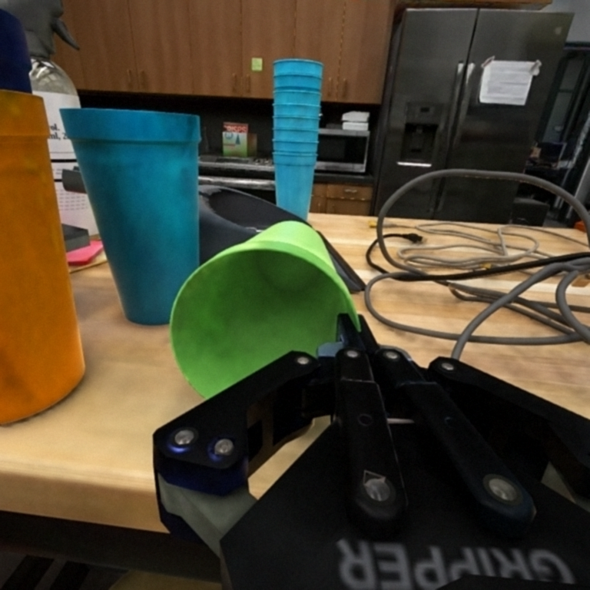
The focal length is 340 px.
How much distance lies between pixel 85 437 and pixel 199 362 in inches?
2.70

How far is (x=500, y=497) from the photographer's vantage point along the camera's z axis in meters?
0.07

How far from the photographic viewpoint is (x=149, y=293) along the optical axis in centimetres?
25.3

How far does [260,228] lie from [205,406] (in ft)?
1.47

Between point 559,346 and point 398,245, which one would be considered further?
point 398,245

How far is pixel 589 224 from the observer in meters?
0.25

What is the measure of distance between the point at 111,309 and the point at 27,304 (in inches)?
5.31

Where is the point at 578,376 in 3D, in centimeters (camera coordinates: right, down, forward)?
(19.5, 5.6, 23.1)

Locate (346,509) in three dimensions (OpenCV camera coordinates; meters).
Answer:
(0.010, 0.043, 0.067)

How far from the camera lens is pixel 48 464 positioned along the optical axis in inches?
6.14

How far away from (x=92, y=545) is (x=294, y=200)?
1.582ft

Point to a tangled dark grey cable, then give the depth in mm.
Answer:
(579,271), 229 mm

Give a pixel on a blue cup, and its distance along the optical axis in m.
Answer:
(155, 256), 0.240 m

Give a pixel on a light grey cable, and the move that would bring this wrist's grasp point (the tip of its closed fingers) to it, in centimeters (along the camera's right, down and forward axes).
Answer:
(485, 264), offset (19.2, -5.3, 21.8)

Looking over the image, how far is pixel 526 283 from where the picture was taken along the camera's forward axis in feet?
0.70

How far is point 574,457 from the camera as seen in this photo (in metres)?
0.08

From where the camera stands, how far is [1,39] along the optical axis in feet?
0.42

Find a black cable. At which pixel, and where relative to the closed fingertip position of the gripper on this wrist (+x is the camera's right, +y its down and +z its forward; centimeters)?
(431,278), offset (9.7, -3.3, 13.7)

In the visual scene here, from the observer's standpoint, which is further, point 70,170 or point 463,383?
point 70,170

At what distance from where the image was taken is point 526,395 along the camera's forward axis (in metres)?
0.10

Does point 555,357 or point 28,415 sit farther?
point 555,357
